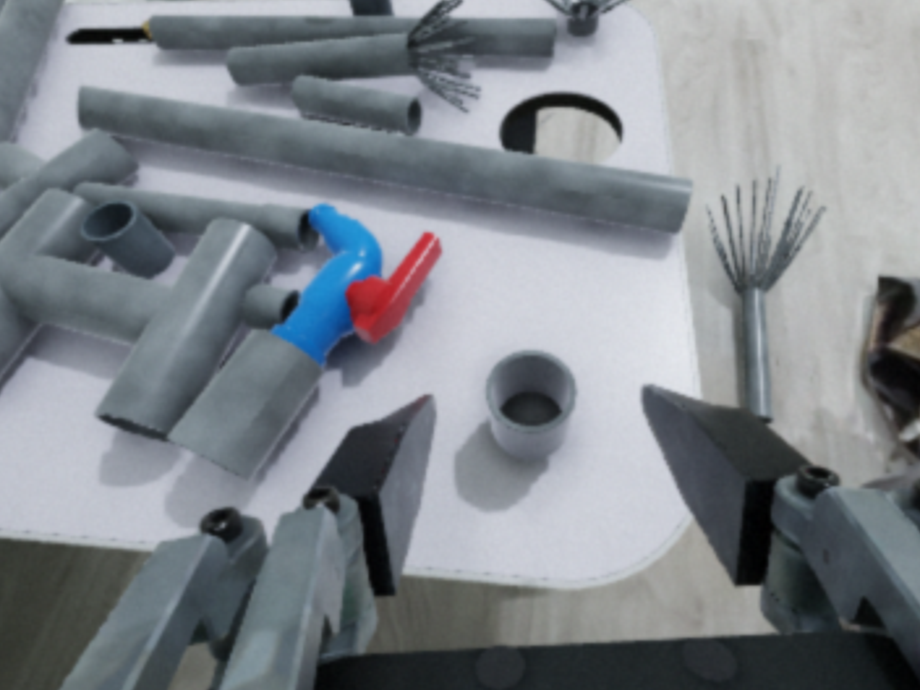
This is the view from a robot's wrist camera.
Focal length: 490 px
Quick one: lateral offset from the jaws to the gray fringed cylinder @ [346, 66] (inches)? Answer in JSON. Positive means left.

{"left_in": 4.2}

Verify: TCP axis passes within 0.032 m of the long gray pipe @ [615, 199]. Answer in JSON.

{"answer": false}

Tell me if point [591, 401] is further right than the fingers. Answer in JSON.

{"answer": true}

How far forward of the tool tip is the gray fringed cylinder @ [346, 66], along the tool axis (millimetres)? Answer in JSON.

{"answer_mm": 207}

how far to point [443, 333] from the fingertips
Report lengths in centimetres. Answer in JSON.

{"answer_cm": 10.1}

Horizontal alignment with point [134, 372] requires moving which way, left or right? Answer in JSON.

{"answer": "left"}

